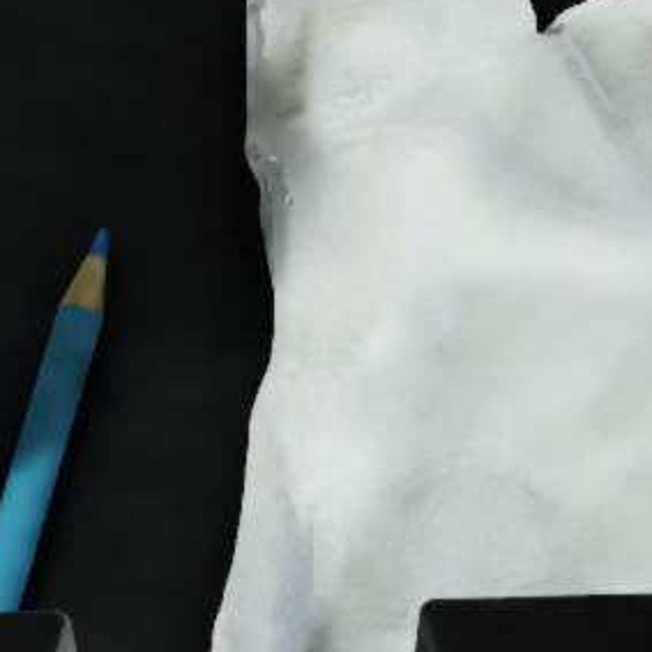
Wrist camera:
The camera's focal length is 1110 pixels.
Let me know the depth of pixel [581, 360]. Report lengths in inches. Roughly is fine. 6 in
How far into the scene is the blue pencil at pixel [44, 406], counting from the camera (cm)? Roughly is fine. 17 cm
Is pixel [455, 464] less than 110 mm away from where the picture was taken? No
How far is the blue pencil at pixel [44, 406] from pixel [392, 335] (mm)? 54 mm
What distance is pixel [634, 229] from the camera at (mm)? 168 mm
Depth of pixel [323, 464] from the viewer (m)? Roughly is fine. 0.16 m
